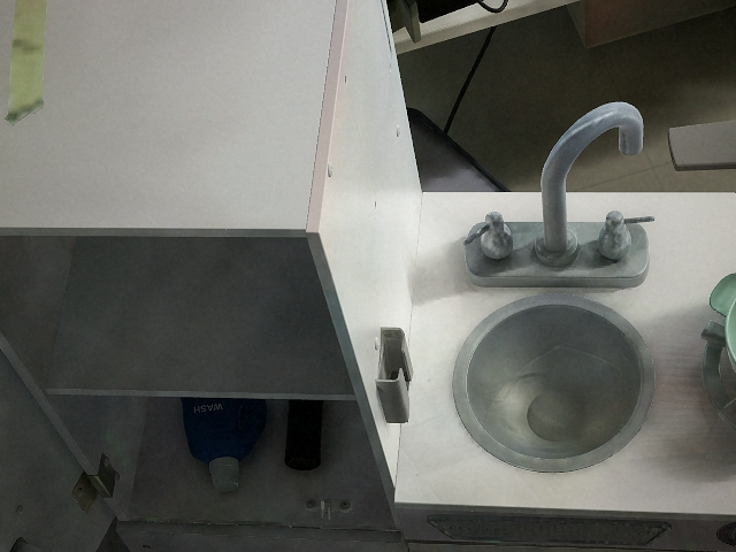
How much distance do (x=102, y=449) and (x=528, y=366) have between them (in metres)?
0.37

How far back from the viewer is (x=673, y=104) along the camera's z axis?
2.51m

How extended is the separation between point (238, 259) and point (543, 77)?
1432 mm

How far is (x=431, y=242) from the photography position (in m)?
1.40

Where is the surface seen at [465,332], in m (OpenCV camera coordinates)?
(0.082, 0.048, 1.345)

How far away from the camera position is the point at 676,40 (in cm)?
257.7

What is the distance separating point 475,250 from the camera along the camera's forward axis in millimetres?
1368

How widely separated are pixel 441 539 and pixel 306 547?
0.12 meters

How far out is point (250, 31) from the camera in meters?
1.05

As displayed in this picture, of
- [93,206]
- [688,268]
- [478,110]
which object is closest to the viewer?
[93,206]

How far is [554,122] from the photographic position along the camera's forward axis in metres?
2.52

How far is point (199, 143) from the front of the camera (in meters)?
1.01

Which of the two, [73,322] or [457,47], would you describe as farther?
[457,47]

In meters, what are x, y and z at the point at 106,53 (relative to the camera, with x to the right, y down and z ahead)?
(-0.174, -0.148, 1.055)

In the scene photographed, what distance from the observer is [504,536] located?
1.32 meters

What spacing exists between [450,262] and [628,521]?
0.27m

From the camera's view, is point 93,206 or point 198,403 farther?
point 198,403
